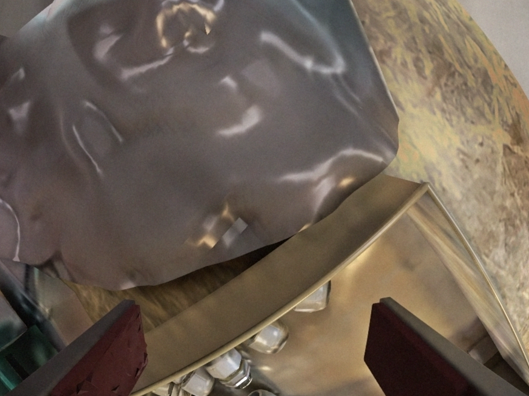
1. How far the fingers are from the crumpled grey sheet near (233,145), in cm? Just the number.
12.0
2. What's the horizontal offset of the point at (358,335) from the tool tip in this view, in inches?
right: 3.6
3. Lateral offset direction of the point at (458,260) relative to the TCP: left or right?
right
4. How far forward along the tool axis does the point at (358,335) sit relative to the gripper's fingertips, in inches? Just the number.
5.5
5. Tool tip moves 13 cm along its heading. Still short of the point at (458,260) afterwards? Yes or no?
No.
